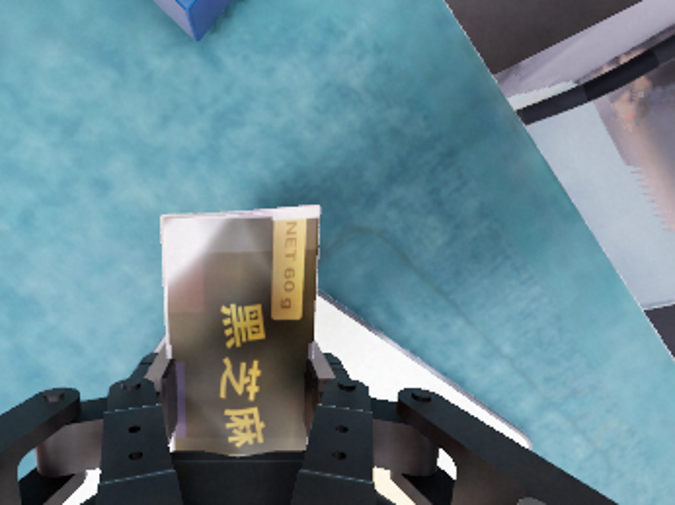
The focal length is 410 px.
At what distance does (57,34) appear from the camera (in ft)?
0.62

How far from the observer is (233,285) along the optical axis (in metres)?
0.12

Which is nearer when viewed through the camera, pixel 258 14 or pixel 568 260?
pixel 258 14

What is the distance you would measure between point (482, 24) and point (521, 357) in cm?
30.3

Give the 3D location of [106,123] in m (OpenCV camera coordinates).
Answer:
(-0.122, -0.065, 0.199)

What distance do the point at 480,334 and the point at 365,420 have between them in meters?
0.19

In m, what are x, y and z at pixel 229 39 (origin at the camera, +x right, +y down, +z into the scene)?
(-0.058, -0.103, 0.210)

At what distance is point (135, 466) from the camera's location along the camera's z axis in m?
0.06

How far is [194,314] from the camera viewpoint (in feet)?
0.40

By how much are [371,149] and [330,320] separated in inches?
3.72

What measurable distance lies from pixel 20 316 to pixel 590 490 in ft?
0.83

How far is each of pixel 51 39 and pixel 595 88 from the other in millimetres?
353

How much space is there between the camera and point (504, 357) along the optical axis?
0.27 m

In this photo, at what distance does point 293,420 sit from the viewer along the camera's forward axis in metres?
0.13

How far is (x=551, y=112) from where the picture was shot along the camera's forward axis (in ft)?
1.21

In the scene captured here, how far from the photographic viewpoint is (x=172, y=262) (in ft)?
0.39

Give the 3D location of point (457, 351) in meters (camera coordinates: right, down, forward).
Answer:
(0.064, 0.062, 0.259)

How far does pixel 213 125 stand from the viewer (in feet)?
0.70

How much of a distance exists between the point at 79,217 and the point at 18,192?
0.03 metres
